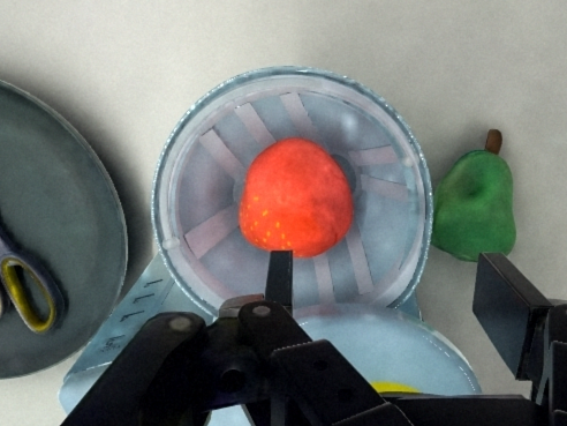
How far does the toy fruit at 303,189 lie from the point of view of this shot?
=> 20.7 cm
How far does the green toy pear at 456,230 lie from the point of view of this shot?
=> 34.8 cm
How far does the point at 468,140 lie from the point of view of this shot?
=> 39.3 cm
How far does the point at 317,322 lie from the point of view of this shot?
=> 21.0 cm
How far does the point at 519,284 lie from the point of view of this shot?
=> 13.9 cm
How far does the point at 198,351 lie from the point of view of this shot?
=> 11.2 cm
